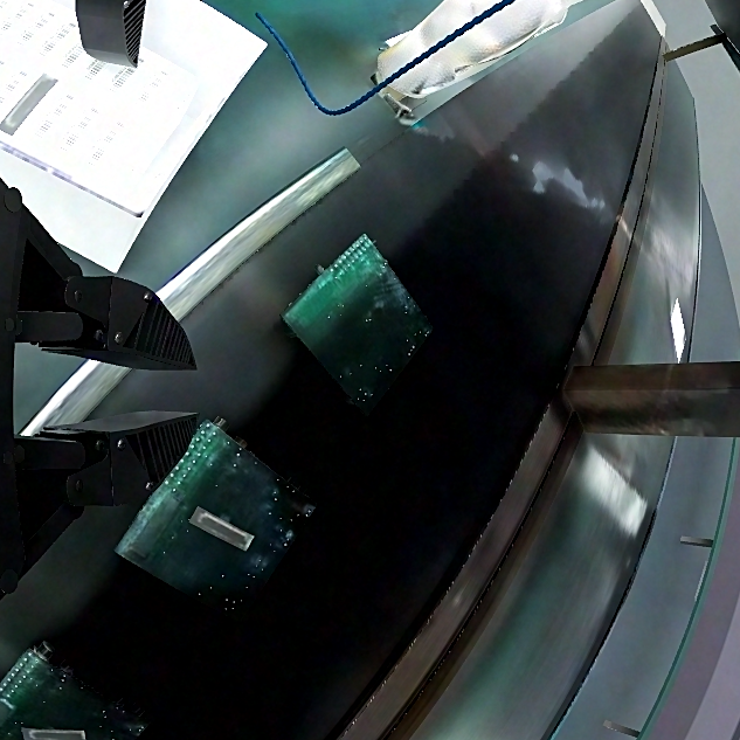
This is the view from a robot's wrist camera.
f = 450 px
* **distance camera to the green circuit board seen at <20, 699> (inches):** 6
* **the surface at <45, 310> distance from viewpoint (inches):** 4
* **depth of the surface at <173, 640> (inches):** 9
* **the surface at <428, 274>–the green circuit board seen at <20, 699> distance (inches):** 17
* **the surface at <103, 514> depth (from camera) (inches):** 9
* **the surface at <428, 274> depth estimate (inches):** 15
